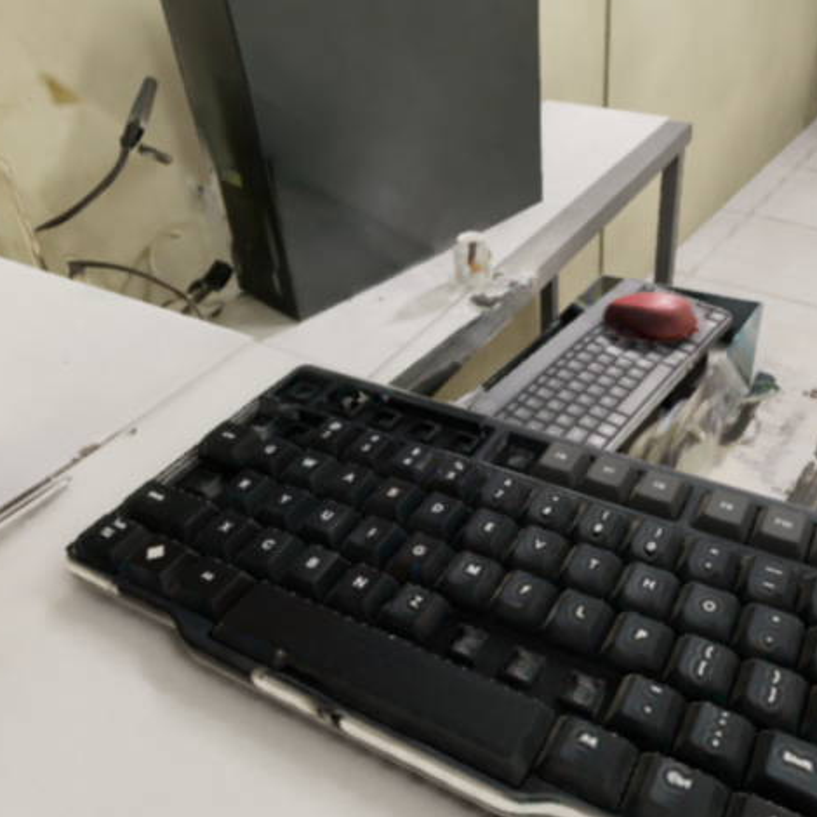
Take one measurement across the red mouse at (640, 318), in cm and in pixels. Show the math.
True span ~ 10.0 cm
Opposite edges: (603, 318), (704, 318)
Apparent span = 704 - 603 = 101 px
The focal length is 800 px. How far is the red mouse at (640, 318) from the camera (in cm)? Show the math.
Distance = focal length * true span / apparent span = 800 * 10.0 / 101 = 79.2 cm
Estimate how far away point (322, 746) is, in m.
0.23
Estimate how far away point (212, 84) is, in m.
0.67
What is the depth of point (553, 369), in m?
0.76
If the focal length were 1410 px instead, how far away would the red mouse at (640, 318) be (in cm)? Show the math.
Distance = focal length * true span / apparent span = 1410 * 10.0 / 101 = 139.6 cm
